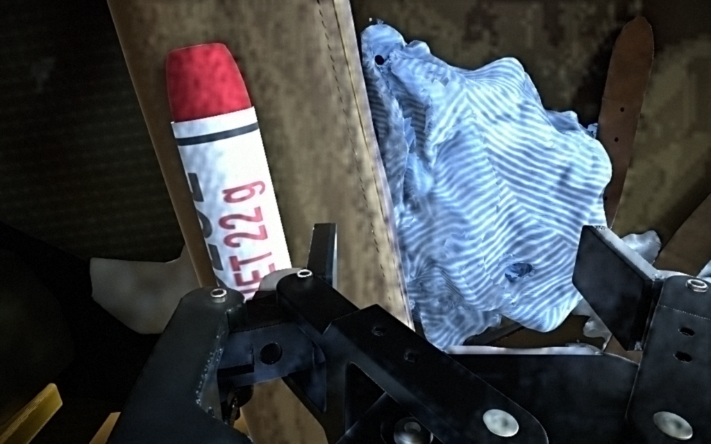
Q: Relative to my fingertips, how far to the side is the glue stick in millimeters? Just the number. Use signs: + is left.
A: +80
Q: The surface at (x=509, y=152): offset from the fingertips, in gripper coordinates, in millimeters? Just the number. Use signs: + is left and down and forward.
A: (-90, +26, +225)
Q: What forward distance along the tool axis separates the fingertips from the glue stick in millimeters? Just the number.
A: 38
